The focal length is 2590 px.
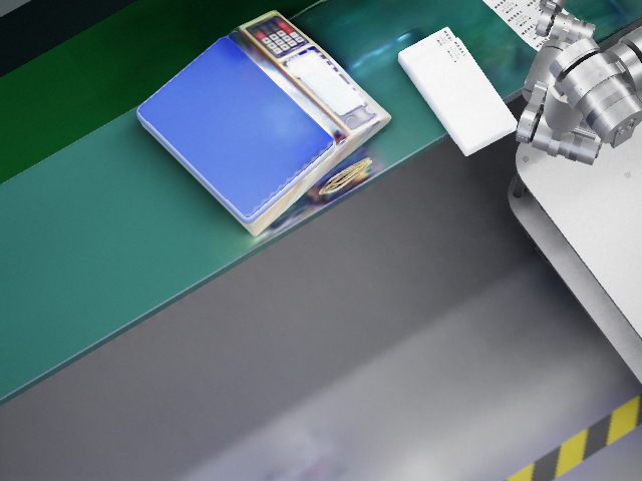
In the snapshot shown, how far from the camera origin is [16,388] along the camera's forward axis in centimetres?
440.0

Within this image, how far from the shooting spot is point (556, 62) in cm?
402.7

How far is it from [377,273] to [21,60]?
99.9cm

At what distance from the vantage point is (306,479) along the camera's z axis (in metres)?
5.12

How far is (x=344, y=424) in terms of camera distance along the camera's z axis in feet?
16.95

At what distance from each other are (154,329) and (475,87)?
100.3 centimetres

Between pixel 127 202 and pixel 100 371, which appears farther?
pixel 100 371

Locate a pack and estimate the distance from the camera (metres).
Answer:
[470, 113], 4.559 metres

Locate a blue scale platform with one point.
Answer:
(226, 123)

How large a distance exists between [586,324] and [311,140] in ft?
3.34

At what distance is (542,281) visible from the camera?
5.30m

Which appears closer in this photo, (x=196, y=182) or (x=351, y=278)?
(x=196, y=182)

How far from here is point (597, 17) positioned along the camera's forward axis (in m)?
4.71

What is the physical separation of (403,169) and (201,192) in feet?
3.03

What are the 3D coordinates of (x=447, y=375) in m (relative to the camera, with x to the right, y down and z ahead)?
(0.255, 0.271, 5.213)

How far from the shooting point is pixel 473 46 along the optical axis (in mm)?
4681

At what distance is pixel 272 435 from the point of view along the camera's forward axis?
5.15m

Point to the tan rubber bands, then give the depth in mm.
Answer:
(354, 169), 4571 mm

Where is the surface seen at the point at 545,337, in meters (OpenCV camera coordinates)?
(0.454, 0.196, 5.251)
